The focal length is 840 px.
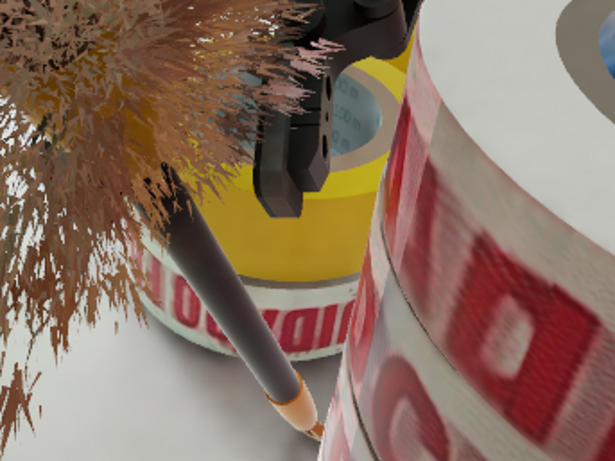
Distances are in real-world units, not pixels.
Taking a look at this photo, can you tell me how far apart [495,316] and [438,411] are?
0.029 metres

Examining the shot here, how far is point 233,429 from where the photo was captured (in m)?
0.335

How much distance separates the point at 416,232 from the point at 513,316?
27mm

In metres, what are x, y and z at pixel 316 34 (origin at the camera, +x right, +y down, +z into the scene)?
(0.002, -0.047, 0.198)

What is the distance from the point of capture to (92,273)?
1.280 feet

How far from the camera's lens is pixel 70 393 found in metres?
0.339

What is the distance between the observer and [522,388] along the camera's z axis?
12.9 centimetres

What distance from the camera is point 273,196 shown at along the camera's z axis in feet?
0.619

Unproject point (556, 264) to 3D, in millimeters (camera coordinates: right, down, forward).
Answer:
(34, 5, 115)

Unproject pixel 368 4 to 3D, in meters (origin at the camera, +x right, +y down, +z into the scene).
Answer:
(0.014, -0.053, 0.194)

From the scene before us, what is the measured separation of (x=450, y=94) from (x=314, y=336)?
0.233 meters

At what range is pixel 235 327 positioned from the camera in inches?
9.08

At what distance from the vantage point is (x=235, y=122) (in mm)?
173

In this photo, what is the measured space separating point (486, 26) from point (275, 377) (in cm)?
14.7

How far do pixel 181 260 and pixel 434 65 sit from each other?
8.4cm

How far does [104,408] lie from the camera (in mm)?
336

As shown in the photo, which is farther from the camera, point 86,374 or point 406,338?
point 86,374

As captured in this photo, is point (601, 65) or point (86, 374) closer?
point (601, 65)

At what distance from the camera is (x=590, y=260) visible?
110 millimetres
